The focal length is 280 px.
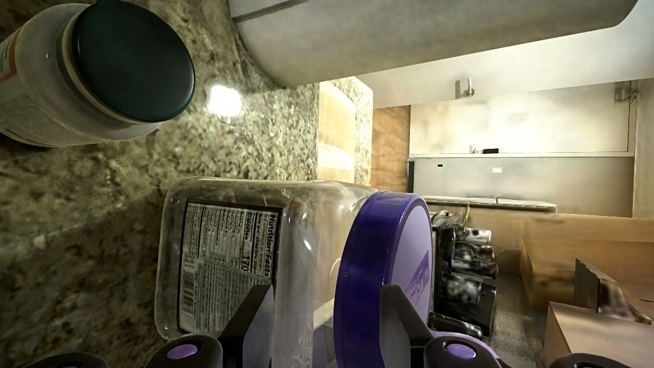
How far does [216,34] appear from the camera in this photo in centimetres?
24.5

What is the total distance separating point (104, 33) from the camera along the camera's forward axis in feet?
0.29

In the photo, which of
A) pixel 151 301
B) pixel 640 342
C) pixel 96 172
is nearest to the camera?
pixel 96 172

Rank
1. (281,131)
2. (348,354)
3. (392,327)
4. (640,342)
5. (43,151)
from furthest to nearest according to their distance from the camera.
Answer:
(640,342)
(281,131)
(43,151)
(348,354)
(392,327)

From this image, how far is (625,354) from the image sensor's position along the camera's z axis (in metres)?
1.04

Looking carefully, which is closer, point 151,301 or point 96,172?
point 96,172

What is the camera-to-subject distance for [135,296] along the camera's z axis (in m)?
0.20

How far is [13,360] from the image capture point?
0.15m

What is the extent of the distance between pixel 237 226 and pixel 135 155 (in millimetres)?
96

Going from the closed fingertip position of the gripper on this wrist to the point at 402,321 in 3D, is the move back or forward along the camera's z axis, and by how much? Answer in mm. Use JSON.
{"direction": "back", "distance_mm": 29}

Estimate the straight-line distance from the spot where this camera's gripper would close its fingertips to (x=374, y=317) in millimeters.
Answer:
35

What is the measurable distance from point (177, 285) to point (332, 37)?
0.22 metres

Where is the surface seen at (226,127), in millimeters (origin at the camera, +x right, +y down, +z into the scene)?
(-91, -51, 258)

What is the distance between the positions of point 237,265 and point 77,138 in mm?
94

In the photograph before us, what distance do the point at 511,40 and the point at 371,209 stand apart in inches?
6.95

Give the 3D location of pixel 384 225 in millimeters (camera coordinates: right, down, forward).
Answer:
(28, 20, 137)

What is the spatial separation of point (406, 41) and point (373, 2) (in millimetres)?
38

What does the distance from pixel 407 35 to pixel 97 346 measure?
0.30 metres

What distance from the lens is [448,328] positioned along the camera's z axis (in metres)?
1.59

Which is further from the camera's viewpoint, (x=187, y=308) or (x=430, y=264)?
(x=430, y=264)

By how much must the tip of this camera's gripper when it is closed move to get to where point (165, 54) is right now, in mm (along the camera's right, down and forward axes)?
(-59, -92, 9)

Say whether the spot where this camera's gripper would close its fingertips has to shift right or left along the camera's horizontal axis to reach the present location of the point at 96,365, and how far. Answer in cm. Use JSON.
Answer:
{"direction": "left", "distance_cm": 3.7}

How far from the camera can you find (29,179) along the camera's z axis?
15.0cm

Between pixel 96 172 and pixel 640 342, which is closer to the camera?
pixel 96 172

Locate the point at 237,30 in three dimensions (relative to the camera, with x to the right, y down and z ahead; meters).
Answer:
(-0.084, -0.143, 0.265)

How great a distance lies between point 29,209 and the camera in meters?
0.15

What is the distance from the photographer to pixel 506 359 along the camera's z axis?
1.49 meters
